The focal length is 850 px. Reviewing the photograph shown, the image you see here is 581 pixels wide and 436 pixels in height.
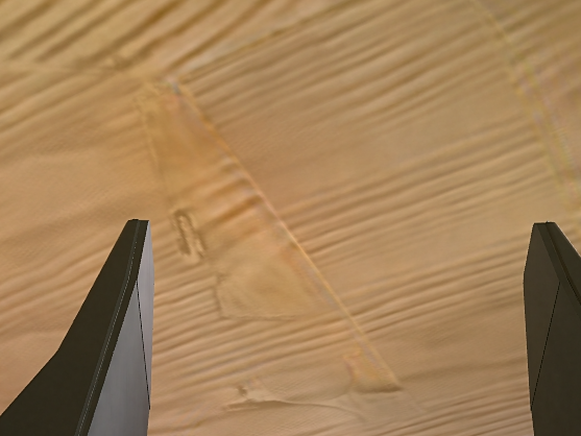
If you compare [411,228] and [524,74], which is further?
[411,228]

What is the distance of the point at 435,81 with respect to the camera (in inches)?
8.83

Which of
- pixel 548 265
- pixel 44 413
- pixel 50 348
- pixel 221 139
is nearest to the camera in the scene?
pixel 44 413

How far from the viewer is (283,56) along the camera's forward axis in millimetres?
220

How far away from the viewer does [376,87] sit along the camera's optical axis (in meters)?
0.226

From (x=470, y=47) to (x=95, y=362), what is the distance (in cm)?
14.8

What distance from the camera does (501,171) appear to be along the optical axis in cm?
24.5

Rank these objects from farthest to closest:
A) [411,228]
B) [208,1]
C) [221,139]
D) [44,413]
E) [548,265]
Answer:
[411,228], [221,139], [208,1], [548,265], [44,413]

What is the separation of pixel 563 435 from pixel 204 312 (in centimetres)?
18.9

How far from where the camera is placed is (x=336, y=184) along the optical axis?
9.84 inches

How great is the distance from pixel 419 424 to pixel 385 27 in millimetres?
177

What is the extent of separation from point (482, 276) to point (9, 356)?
172mm

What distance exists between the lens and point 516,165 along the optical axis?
0.243m

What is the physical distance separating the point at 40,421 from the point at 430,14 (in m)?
0.152

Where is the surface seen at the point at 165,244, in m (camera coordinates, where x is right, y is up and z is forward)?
(-0.040, -0.008, 0.270)

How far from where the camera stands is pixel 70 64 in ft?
0.735

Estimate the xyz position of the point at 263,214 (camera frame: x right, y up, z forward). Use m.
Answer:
(-0.008, 0.001, 0.259)

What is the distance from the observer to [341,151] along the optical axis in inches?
9.51

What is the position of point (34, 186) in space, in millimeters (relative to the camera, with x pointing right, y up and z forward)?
(-77, 10, 254)

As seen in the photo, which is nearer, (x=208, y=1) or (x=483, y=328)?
(x=208, y=1)

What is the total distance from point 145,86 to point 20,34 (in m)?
0.034

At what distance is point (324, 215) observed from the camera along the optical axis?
25.9 cm

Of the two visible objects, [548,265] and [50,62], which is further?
[50,62]
